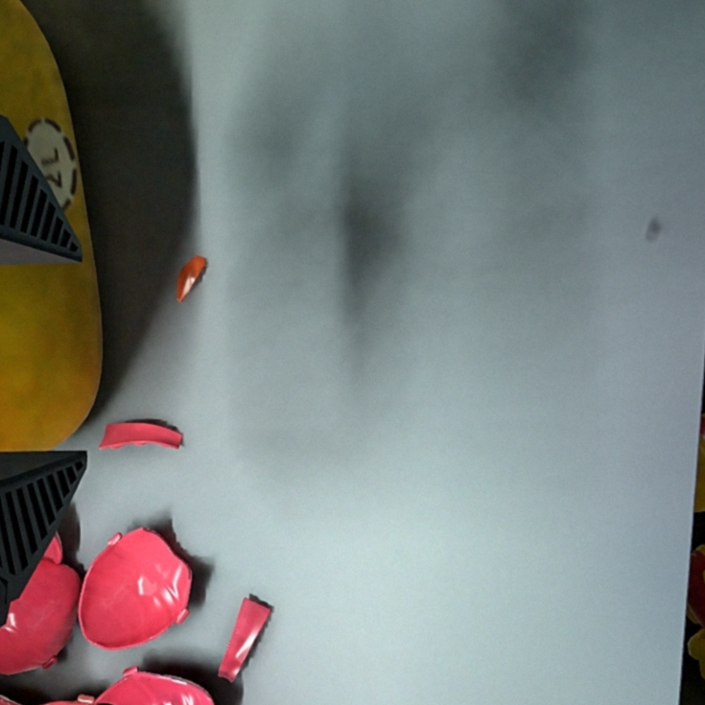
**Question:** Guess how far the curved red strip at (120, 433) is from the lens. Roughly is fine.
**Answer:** 30 cm

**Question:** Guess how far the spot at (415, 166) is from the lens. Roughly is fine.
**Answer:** 28 cm

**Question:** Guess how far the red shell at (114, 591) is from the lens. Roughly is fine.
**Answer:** 30 cm

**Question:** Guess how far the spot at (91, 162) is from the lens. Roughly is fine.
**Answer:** 31 cm

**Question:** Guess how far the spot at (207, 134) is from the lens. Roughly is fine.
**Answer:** 30 cm

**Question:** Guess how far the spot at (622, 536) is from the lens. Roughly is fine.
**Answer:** 26 cm

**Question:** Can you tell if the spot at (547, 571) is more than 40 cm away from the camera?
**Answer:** No

